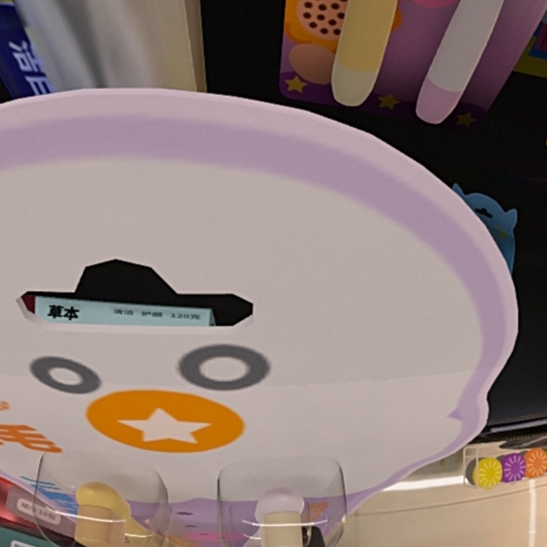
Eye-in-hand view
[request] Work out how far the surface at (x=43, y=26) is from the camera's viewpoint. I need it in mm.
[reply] 97 millimetres
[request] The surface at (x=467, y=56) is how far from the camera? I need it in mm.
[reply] 124 millimetres
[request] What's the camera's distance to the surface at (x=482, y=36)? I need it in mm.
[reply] 116 millimetres
